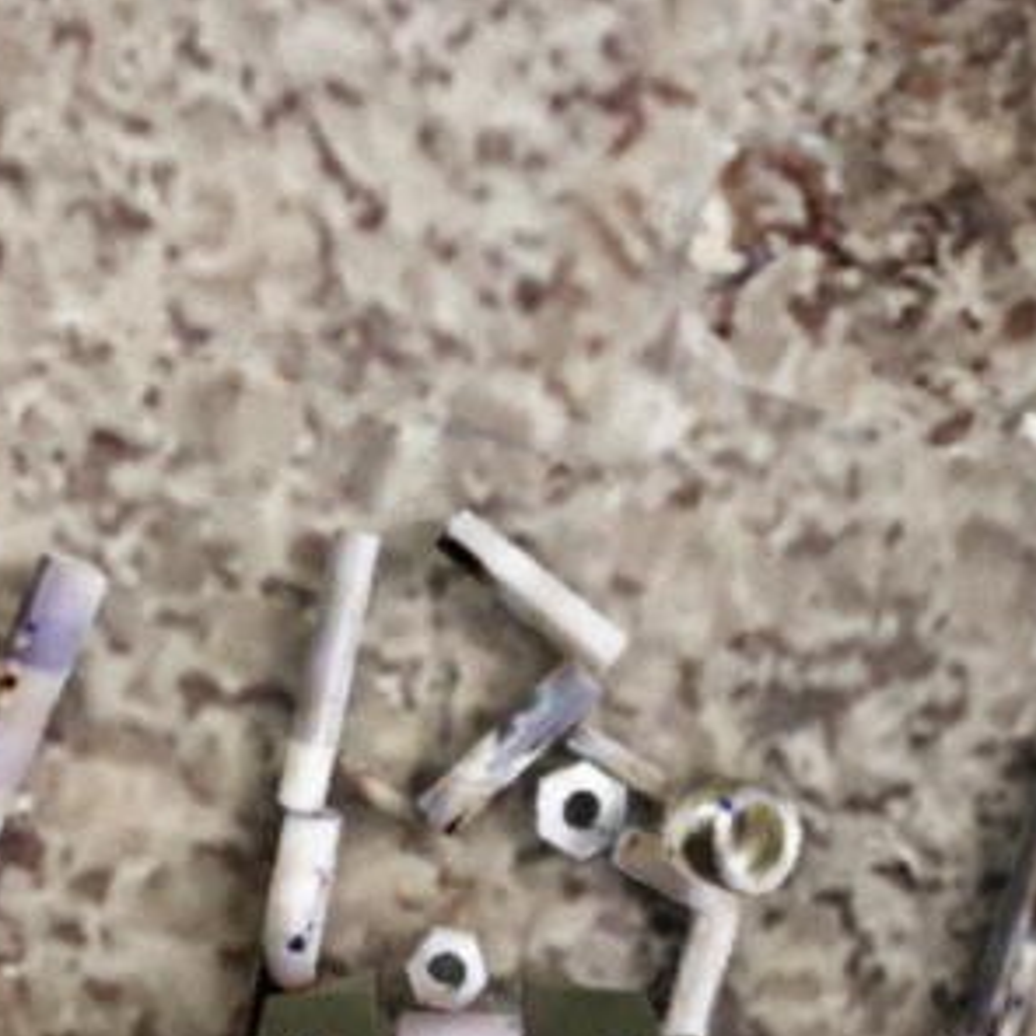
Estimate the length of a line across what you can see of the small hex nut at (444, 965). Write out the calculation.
Actual size ≈ 1.2 cm
Edges: (432, 928), (460, 1011)
Apparent size = √((460 − 432)² + (1011 − 928)²) = 88 px
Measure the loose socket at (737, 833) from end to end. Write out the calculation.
Actual size ≈ 1.9 cm
Edges: (665, 809), (797, 853)
Apparent size = √((797 − 665)² + (853 − 809)²) = 139 px
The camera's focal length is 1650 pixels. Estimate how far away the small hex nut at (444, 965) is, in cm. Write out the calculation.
Depth = focal length × actual size / apparent size = 1650 × 1.2 / 88 = 22.5 cm
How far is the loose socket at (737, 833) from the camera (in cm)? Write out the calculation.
Depth = focal length × actual size / apparent size = 1650 × 1.9 / 139 = 22.6 cm
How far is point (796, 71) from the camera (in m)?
0.240
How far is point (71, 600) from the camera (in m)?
0.225
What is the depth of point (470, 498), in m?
0.237
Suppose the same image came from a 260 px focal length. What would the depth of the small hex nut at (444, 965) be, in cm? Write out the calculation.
Depth = focal length × actual size / apparent size = 260 × 1.2 / 88 = 3.5 cm
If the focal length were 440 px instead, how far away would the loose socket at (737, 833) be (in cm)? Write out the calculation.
Depth = focal length × actual size / apparent size = 440 × 1.9 / 139 = 6.0 cm
